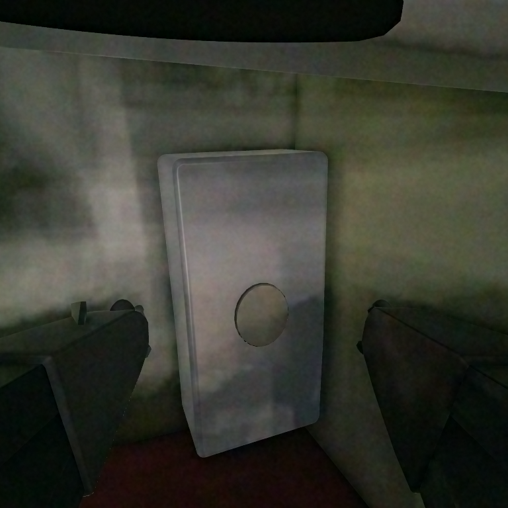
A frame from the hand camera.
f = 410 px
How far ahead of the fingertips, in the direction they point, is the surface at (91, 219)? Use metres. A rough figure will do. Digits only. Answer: 0.02
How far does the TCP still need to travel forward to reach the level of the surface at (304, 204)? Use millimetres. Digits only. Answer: 17
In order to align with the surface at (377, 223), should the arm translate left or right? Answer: right
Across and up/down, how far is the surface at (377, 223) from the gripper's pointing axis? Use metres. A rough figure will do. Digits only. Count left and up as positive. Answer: (-0.03, 0.02)
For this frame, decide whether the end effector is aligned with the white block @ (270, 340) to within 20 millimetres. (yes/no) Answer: yes
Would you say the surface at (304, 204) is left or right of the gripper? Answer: right
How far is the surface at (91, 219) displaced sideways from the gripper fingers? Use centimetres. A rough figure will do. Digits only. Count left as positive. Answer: 4
